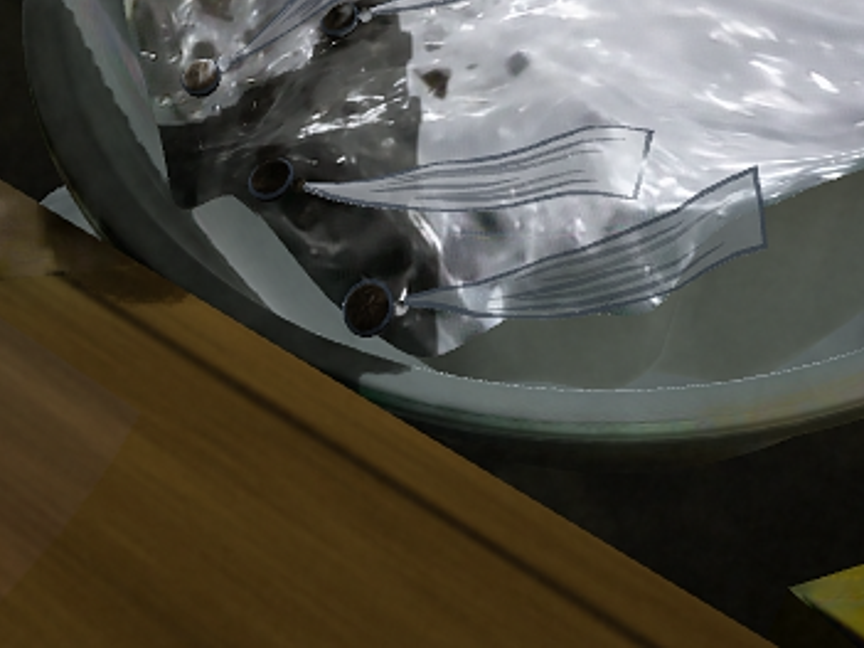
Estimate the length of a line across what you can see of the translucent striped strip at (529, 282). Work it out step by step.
Real span ≈ 17.8 cm
Edges: (354, 334), (765, 214)
Apparent span = sqrt((765 - 354)^2 + (334 - 214)^2) = 428 px
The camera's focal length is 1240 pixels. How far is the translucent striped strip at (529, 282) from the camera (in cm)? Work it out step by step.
Depth = focal length * real span / apparent span = 1240 * 17.8 / 428 = 51.6 cm
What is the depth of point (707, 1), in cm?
58.9
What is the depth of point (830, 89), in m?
0.557
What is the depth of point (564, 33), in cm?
59.0
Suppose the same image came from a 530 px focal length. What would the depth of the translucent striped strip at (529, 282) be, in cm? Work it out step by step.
Depth = focal length * real span / apparent span = 530 * 17.8 / 428 = 22.0 cm
